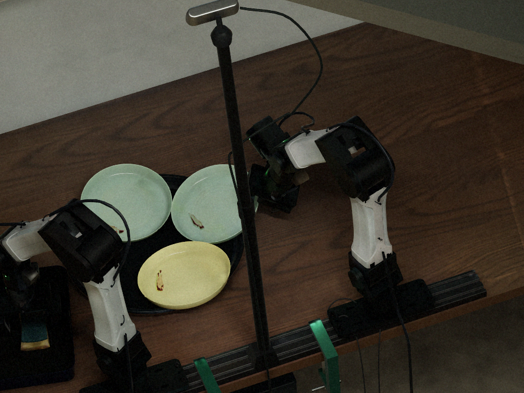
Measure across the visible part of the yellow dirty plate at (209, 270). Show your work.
True size ≈ 18.5 cm
Opposite edges: (138, 286), (230, 263)
Size in the image = sqrt((230 - 138)^2 + (286 - 263)^2) = 95 px
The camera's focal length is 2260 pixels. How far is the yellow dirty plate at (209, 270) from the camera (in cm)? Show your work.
Distance from the camera = focal length * true size / size in the image = 2260 * 18.5 / 95 = 440.1 cm
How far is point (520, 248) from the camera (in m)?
4.436
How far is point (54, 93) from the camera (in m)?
4.726
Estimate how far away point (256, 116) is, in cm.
473.1
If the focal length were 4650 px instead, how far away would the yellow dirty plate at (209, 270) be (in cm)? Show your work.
Distance from the camera = focal length * true size / size in the image = 4650 * 18.5 / 95 = 905.5 cm
